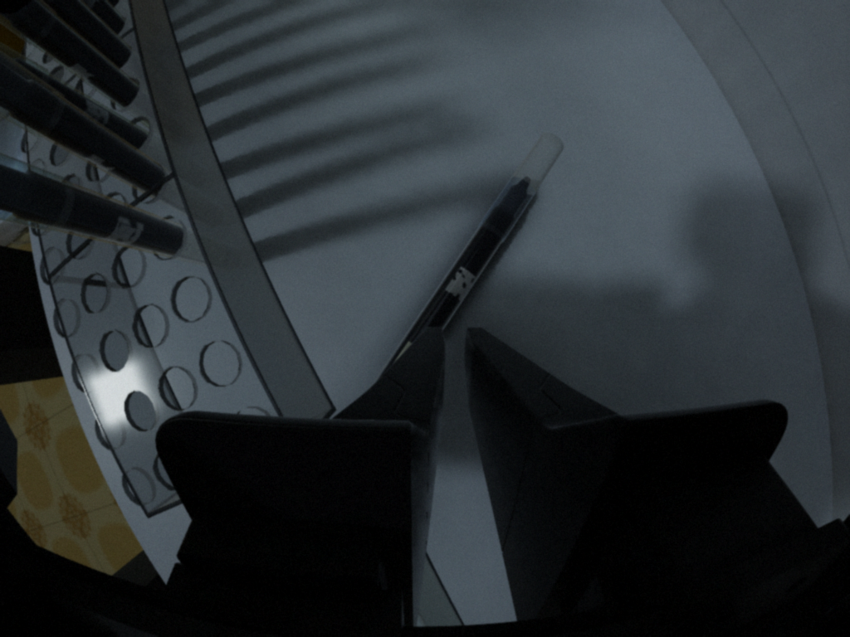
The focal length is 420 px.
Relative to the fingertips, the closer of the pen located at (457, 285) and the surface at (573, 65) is the pen located at (457, 285).
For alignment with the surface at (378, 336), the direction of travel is left.
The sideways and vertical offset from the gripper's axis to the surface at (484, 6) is 2.0 centimeters right and 11.4 centimeters up.
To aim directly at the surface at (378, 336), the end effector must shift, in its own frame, down.
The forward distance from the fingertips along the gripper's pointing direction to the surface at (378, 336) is 2.9 centimeters.
